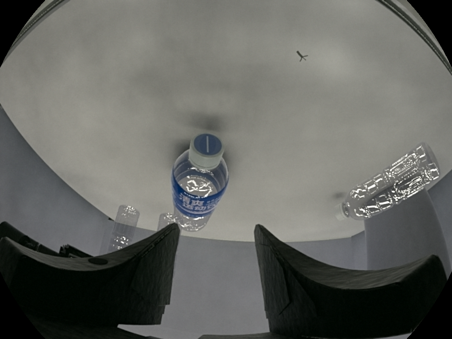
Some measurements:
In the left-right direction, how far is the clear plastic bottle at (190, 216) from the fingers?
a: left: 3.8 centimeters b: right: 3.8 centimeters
a
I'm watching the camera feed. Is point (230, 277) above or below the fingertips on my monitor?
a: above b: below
b
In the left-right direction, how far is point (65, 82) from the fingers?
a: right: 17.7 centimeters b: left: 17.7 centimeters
b
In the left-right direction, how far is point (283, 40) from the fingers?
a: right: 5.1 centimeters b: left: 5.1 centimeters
a
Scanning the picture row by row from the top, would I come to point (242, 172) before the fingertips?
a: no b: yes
b
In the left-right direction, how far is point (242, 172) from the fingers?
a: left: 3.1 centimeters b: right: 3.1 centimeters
b
